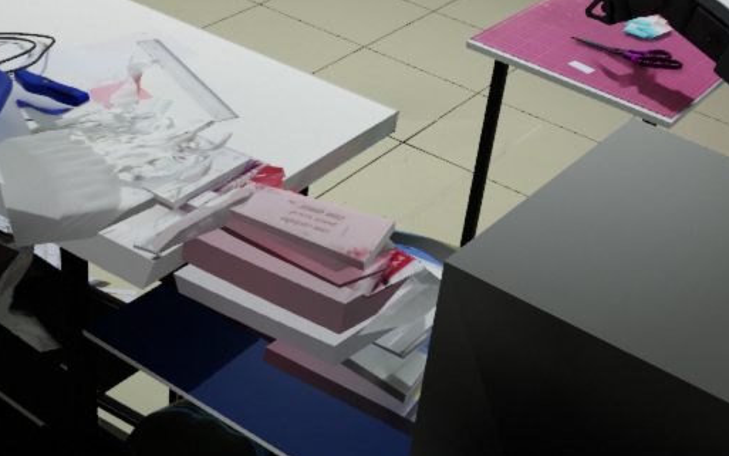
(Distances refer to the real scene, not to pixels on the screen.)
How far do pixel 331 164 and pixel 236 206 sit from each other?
0.34 m

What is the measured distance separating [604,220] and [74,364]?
2.952 ft

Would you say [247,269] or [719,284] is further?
[247,269]

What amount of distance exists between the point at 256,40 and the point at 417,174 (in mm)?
947

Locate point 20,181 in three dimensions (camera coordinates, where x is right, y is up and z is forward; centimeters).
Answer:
(-49.3, 6.6, 169.2)

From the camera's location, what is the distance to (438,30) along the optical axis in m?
4.27

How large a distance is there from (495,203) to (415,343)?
1.76m

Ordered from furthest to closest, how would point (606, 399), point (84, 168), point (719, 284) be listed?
1. point (84, 168)
2. point (719, 284)
3. point (606, 399)

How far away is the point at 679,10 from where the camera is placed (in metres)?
2.14

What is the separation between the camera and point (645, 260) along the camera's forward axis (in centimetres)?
130.1

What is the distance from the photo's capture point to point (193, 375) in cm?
168.0

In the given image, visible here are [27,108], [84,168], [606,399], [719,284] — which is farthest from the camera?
[27,108]

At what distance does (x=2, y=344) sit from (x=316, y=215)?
80.0 cm

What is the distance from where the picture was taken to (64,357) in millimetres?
2077

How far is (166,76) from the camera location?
2036mm

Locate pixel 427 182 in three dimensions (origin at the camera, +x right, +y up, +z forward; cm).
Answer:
(18.2, 13.2, 335.7)

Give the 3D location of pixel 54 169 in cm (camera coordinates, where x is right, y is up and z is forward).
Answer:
(-44.5, 8.3, 169.4)

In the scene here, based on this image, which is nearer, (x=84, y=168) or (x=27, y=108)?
(x=84, y=168)

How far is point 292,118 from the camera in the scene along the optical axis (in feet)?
6.42

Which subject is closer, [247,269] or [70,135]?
[247,269]

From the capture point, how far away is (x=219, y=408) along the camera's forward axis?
1628 millimetres

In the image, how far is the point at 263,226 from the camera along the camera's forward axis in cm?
156.4

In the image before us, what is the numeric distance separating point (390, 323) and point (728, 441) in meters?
0.50
